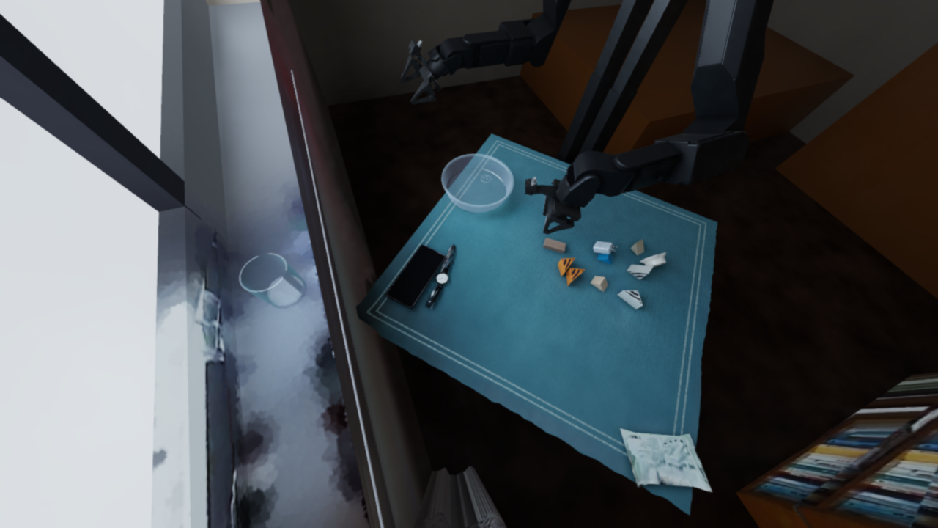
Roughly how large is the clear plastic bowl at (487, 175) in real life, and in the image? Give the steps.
Physical size ≈ 21.6 cm
Opposite edges: (442, 183), (513, 183)
Apparent size = 513 - 442 = 71 px
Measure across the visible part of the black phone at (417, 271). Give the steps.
Physical size ≈ 17.3 cm
Opposite edges: (397, 302), (433, 249)
Apparent size = sqrt((433 - 397)^2 + (302 - 249)^2) = 64 px
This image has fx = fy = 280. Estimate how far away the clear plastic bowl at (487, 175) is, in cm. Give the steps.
Depth = focal length * physical size / apparent size = 280 * 21.6 / 71 = 85.2 cm
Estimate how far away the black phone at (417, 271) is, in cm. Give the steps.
Depth = focal length * physical size / apparent size = 280 * 17.3 / 64 = 75.7 cm
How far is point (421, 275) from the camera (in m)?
0.733
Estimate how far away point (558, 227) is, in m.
0.681
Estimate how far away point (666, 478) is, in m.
0.550
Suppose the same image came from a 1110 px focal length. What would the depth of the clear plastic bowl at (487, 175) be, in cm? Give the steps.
Depth = focal length * physical size / apparent size = 1110 * 21.6 / 71 = 337.7 cm
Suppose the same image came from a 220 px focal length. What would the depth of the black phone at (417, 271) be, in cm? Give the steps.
Depth = focal length * physical size / apparent size = 220 * 17.3 / 64 = 59.5 cm
